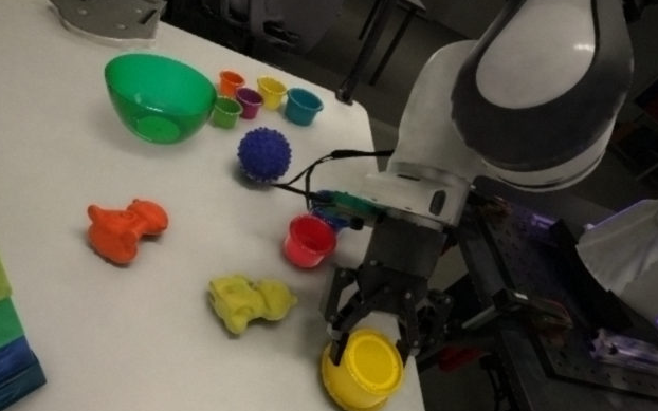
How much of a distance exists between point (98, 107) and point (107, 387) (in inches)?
16.59

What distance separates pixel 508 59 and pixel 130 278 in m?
0.393

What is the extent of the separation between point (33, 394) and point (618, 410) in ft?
1.923

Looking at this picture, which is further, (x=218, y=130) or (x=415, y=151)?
(x=218, y=130)

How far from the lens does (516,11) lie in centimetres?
25.0

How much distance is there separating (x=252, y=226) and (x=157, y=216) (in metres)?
0.136

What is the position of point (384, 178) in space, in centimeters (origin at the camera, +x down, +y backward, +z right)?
(-2.4, -31.5, 4.8)

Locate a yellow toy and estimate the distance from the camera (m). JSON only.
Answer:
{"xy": [227, 292], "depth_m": 0.373}

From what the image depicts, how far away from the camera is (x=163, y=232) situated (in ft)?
1.370

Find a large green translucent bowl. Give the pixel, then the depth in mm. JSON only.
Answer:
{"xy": [174, 99], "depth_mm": 567}

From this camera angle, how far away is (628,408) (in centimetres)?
41.2

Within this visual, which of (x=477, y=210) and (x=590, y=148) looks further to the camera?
(x=477, y=210)

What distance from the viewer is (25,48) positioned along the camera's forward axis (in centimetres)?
53.4

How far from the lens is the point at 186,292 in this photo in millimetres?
379

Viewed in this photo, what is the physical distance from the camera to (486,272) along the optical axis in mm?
473

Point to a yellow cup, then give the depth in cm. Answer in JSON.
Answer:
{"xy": [369, 351], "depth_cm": 37.1}

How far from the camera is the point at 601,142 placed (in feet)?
0.866

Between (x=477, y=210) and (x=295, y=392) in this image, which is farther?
(x=477, y=210)

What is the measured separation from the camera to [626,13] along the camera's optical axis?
0.839 ft

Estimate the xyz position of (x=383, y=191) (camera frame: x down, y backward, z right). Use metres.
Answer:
(-0.011, -0.308, 0.046)

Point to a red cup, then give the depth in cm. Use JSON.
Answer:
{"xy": [308, 228], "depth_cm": 50.5}
